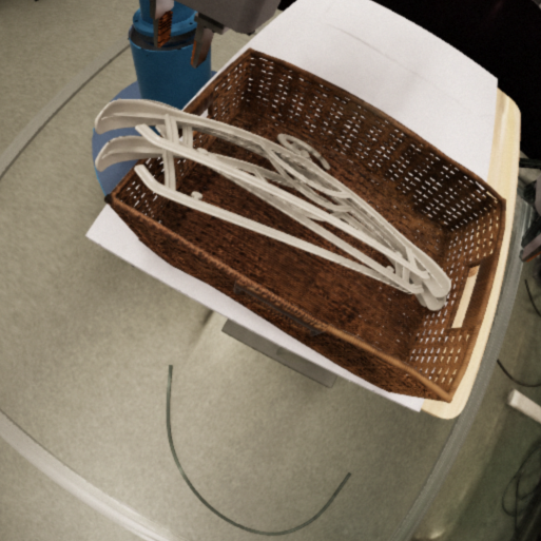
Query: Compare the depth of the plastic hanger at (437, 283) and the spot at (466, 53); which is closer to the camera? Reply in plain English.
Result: Closer: the plastic hanger at (437, 283)
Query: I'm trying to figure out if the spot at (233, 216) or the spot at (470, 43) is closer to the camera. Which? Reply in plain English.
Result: the spot at (233, 216)
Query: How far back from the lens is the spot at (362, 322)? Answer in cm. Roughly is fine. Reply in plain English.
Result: I'd say 41 cm.
